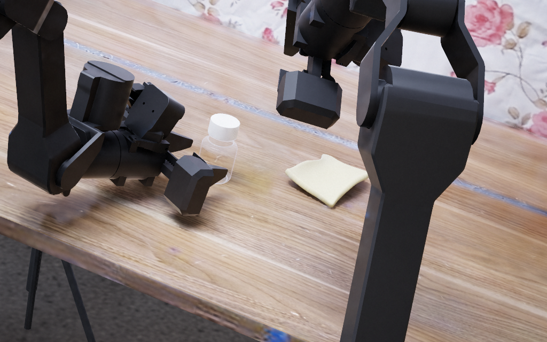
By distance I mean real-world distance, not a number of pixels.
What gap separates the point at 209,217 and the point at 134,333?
1.229 metres

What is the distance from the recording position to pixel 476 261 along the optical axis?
4.296 feet

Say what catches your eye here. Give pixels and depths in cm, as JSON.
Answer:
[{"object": "white bottle cap", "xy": [229, 131], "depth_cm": 129.5}, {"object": "yellow sponge", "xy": [327, 170], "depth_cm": 140.9}]

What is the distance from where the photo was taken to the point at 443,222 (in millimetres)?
1378

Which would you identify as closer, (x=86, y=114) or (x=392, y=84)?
(x=392, y=84)

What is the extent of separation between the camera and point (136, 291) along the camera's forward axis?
256.0cm

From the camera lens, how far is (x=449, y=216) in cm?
139.6

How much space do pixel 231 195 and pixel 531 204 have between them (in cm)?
44.6

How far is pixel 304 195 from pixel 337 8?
15.90 inches

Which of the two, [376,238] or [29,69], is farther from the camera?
[29,69]

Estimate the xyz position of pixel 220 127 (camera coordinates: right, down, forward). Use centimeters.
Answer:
(-6.5, -5.3, 129.2)

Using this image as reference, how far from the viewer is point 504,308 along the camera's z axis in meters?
1.230

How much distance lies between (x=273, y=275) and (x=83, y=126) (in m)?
0.266

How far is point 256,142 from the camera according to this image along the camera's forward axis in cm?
145.3

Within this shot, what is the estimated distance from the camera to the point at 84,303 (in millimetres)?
2473

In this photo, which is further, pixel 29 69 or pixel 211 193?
pixel 211 193

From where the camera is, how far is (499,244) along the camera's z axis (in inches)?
53.56

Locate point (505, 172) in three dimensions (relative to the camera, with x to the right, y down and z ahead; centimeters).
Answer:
(34.0, 0.2, 155.3)
